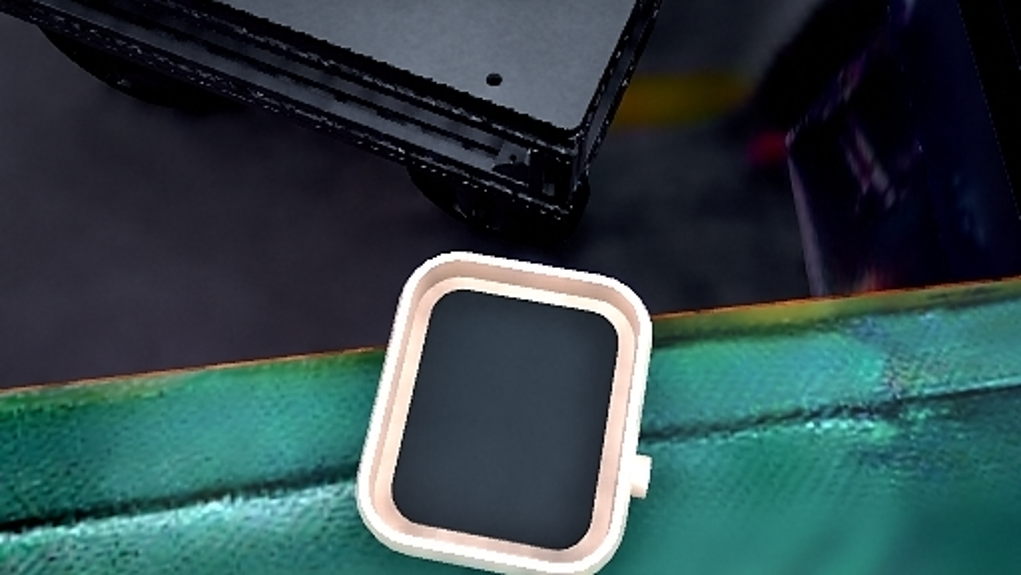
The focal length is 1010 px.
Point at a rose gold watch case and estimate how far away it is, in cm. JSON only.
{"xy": [479, 346], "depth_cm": 15.3}
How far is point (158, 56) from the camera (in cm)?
76.8
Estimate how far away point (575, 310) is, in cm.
15.5
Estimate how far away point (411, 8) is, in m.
0.64
